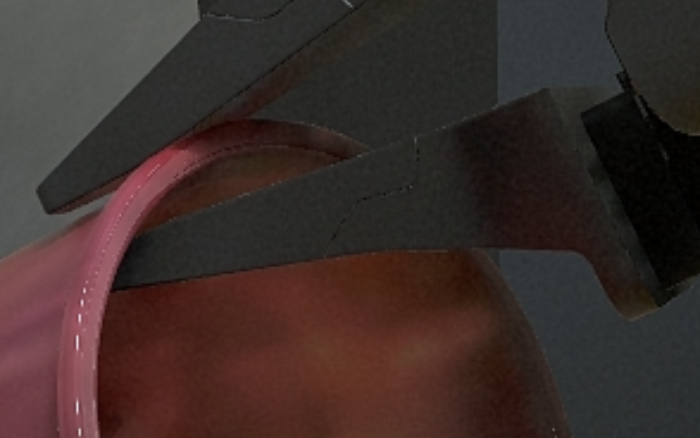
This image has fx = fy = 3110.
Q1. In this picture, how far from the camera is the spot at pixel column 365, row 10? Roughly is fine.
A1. The spot at pixel column 365, row 10 sits about 39 centimetres away.

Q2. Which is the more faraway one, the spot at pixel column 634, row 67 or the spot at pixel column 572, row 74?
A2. The spot at pixel column 572, row 74 is the more distant one.

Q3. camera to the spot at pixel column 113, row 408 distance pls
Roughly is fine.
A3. That's 47 centimetres.

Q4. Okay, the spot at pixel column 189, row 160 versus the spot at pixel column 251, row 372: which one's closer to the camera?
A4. It looks like the spot at pixel column 189, row 160 is nearer.

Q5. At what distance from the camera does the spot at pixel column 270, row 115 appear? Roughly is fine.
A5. The camera is 100 centimetres from the spot at pixel column 270, row 115.

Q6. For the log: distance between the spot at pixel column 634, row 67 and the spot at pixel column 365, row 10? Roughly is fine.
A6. The distance is about 8 centimetres.

